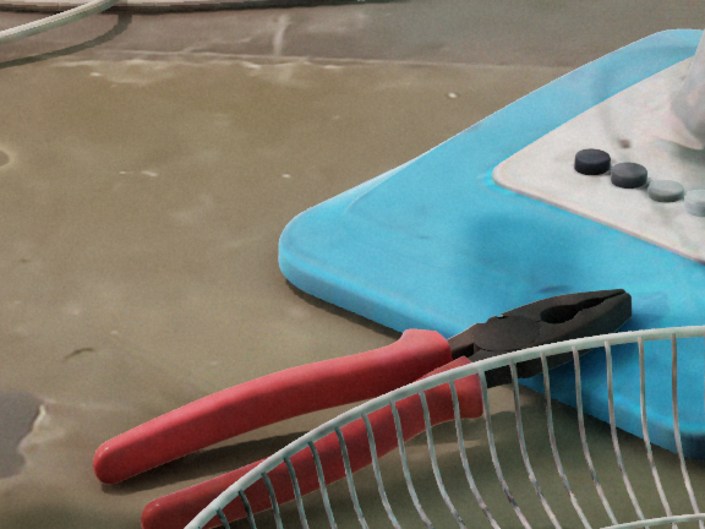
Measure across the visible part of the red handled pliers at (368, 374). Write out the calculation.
Physical span: about 19.1 cm
Edge pixels: (94, 457), (630, 295)
Span in the image = sqrt((630 - 94)^2 + (457 - 295)^2) = 560 px
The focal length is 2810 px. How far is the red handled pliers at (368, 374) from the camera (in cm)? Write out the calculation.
Distance from the camera = focal length * physical span / span in the image = 2810 * 19.1 / 560 = 95.8 cm
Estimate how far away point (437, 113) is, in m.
1.17
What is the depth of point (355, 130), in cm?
115.5
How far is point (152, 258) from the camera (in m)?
1.05
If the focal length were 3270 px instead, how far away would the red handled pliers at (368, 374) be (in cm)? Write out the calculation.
Distance from the camera = focal length * physical span / span in the image = 3270 * 19.1 / 560 = 111.5 cm
